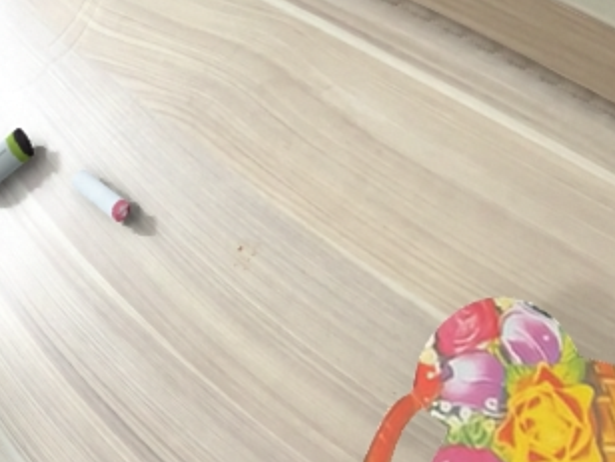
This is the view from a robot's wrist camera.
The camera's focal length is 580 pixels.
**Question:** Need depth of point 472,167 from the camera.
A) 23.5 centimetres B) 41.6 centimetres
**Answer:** A

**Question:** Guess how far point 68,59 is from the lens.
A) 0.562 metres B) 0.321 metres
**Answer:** B

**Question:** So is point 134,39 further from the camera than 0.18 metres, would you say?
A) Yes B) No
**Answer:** A

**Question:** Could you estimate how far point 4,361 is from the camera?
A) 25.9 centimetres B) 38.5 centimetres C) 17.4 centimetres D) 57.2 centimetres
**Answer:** A

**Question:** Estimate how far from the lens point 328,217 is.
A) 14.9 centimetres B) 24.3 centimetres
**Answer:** B

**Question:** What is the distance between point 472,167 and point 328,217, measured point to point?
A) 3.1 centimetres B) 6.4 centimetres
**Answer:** B

